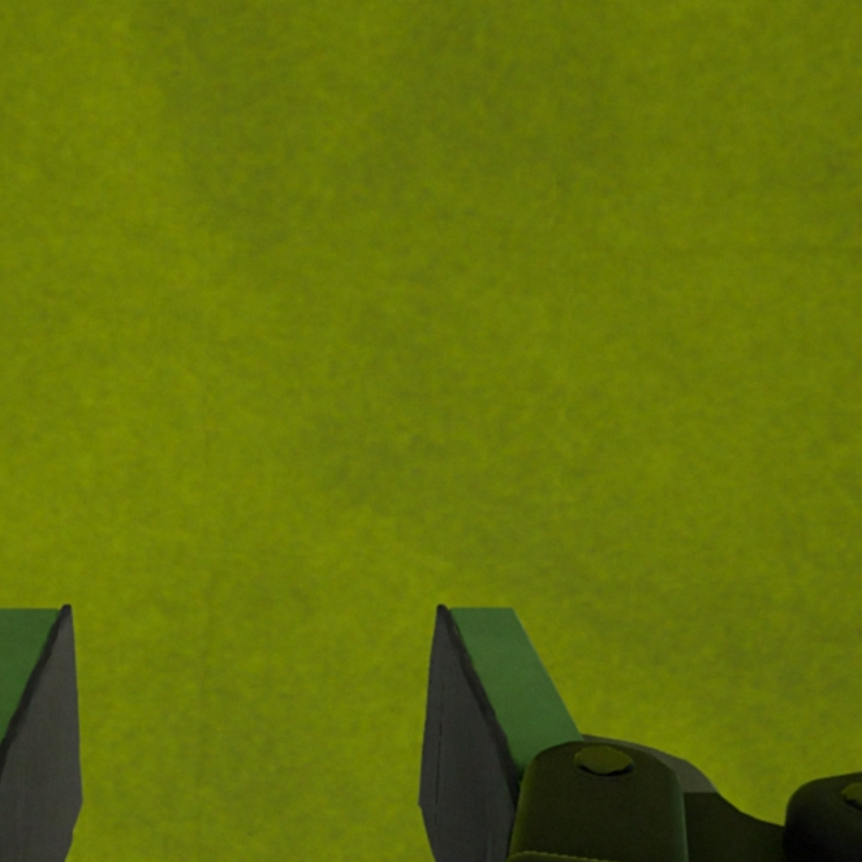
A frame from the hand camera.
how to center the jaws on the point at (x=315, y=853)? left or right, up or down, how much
Correction is 1.2 centimeters to the right and 9.1 centimeters down.
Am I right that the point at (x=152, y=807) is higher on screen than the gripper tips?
No.
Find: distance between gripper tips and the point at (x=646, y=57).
Distance is 16.9 centimeters.
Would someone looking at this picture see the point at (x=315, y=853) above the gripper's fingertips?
No.
